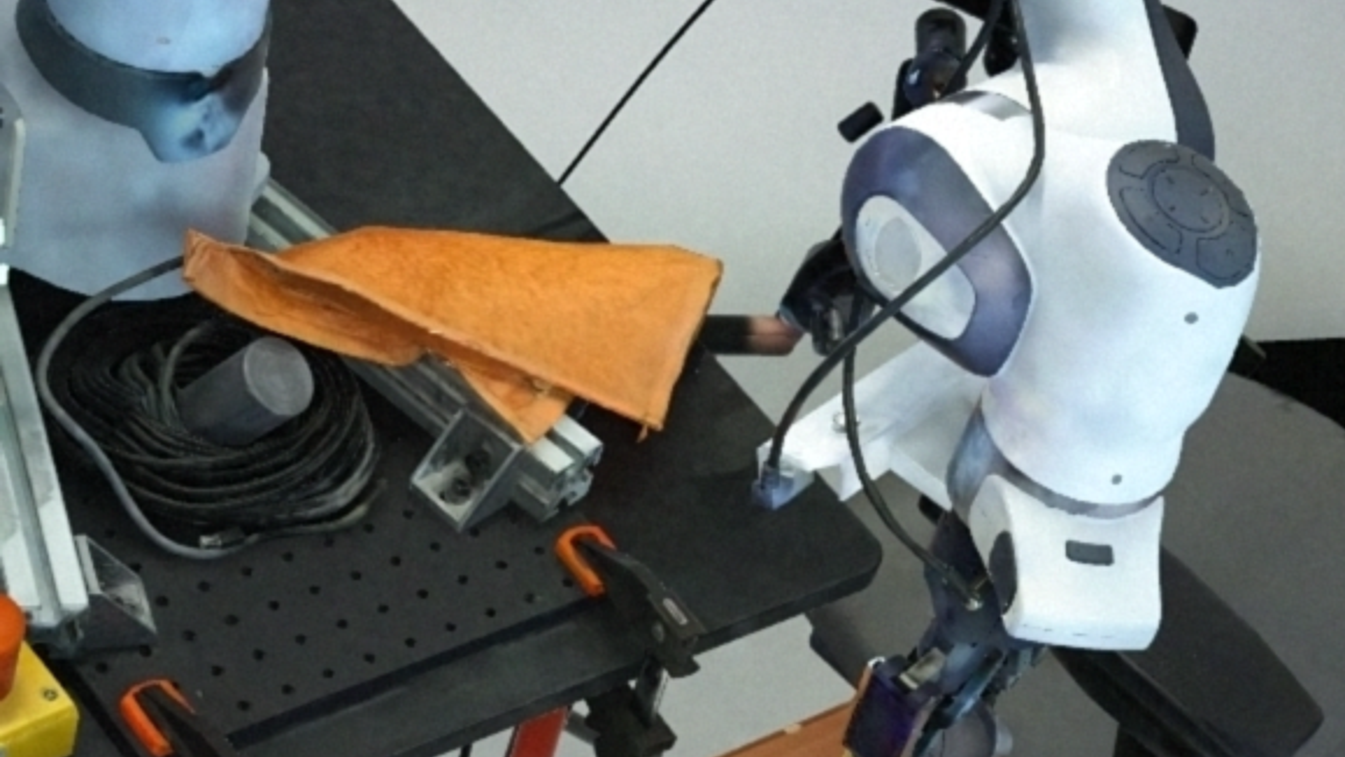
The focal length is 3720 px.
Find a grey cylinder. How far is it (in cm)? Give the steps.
Location: (268, 369)
Opposite edges: (224, 361), (270, 430)
Size in the image = sqrt((270 - 224)^2 + (430 - 361)^2) = 83 px
True size ≈ 4.2 cm
Distance from the camera = focal length * true size / size in the image = 3720 * 4.2 / 83 = 188.2 cm
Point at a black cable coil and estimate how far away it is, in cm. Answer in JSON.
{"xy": [150, 399], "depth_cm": 190.4}
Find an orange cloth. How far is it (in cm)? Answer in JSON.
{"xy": [406, 285], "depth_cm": 194.1}
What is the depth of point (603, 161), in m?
3.38
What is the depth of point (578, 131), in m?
3.40
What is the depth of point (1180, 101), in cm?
158.7
